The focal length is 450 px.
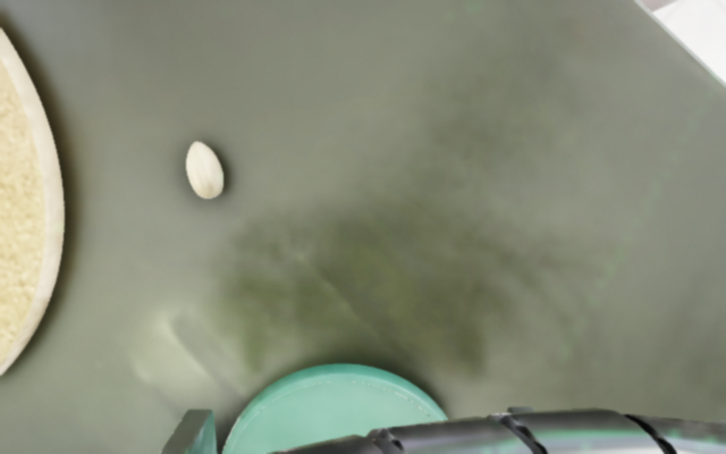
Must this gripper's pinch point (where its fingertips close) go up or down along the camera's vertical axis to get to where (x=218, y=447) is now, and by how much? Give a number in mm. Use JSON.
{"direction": "down", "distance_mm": 18}

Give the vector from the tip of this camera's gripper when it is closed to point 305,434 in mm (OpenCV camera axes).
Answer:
(-19, 9, 6)

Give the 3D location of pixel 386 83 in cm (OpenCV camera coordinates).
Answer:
(0.7, -4.5, 14.1)

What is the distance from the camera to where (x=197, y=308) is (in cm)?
15.4

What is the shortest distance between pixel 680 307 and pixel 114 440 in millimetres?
204

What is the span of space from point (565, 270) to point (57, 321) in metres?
0.174

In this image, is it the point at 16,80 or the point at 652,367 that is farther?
the point at 652,367

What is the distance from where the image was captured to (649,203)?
14.8 cm

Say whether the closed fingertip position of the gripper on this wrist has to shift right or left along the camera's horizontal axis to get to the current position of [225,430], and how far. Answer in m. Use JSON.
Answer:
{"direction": "left", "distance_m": 0.049}

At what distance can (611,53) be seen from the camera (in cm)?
14.0

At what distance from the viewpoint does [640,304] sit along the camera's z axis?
0.154 metres

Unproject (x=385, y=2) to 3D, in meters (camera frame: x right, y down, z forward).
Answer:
(0.007, -0.068, 0.137)

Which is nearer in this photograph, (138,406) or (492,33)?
(492,33)

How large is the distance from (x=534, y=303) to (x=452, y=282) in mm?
29

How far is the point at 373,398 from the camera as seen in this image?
0.152 m

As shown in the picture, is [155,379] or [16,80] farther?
[155,379]

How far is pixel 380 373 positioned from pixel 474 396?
3.6cm

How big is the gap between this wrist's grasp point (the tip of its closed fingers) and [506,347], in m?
0.054

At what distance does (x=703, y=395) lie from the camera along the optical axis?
160mm

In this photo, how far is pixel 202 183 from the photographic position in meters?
0.140

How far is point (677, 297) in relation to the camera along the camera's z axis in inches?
6.05

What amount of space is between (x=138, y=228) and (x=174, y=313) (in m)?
0.031

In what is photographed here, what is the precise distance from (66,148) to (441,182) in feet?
0.397

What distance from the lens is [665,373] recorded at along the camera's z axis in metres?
0.159

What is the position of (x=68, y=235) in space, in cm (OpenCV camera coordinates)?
(-9.7, 0.3, 14.9)
